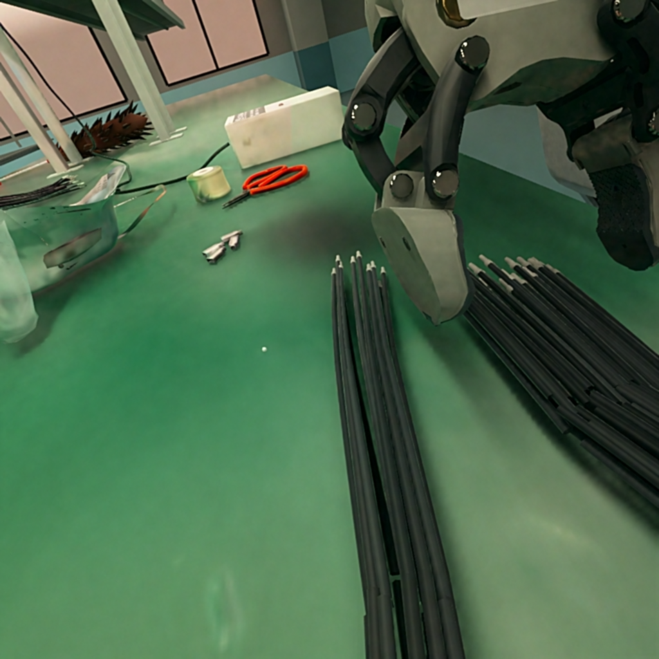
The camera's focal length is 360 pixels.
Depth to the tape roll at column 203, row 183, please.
43.7 cm
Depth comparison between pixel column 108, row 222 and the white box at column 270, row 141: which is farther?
the white box at column 270, row 141
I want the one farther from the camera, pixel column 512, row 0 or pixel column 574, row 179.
pixel column 574, row 179
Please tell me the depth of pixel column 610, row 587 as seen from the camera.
9.2 cm
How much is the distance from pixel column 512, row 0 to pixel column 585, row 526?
15.0 cm
